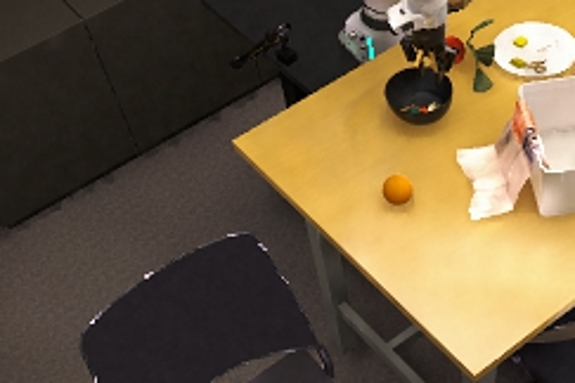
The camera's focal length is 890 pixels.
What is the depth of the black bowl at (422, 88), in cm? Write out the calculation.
True size ≈ 16.7 cm
Edge pixels: (385, 95), (451, 95)
Size in the image = 451 − 385 = 66 px
Distance from the camera = focal length × true size / size in the image = 890 × 16.7 / 66 = 225.2 cm
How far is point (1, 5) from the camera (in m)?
3.126
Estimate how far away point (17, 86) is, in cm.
304.8
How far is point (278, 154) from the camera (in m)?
2.202
